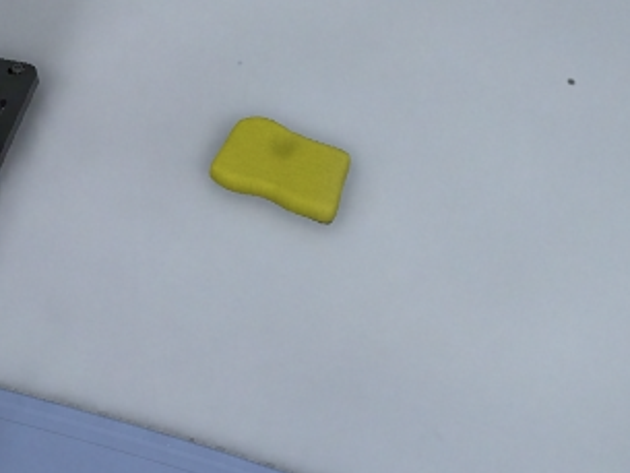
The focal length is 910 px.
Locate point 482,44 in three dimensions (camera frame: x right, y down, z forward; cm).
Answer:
(14.3, -16.3, 76.0)

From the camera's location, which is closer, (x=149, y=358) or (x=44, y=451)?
(x=44, y=451)

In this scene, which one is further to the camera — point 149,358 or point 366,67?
point 366,67

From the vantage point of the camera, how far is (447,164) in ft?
2.280

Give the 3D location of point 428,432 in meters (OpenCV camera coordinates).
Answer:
(0.072, 0.123, 0.591)

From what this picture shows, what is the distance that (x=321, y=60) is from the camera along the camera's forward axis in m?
0.736

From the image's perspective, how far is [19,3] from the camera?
0.741 metres

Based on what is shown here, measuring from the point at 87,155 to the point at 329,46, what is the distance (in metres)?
0.218

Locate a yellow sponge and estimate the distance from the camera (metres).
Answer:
(263, 158), 0.660 metres

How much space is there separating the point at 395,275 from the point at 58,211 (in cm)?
24.2

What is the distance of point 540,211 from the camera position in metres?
0.680

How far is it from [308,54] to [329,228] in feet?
0.541

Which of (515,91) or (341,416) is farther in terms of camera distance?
(515,91)

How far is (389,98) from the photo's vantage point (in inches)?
28.44

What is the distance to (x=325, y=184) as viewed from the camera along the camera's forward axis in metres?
0.652

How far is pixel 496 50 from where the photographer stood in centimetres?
75.7

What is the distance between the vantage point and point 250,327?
616 mm

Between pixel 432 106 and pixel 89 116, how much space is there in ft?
0.882
